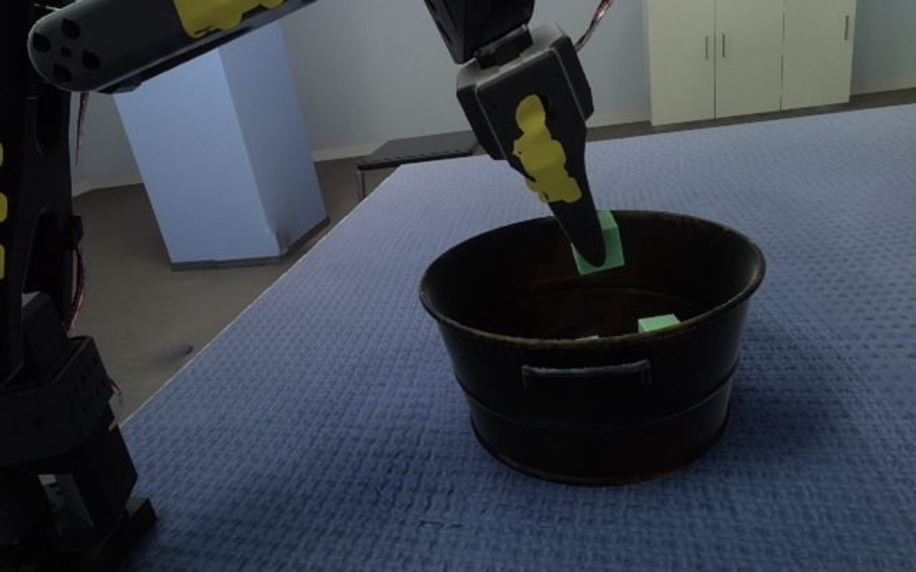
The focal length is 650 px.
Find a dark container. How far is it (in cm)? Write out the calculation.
Pixel: (654, 381)
Endpoints: (446, 348), (741, 348)
Size in pixels = 741 - 446 = 295 px
Actual size ~ 13.7 cm
Depth = focal length * actual size / size in pixels = 650 * 13.7 / 295 = 30.2 cm
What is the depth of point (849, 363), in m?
0.368
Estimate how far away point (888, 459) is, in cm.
29.6
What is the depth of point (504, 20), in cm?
24.4
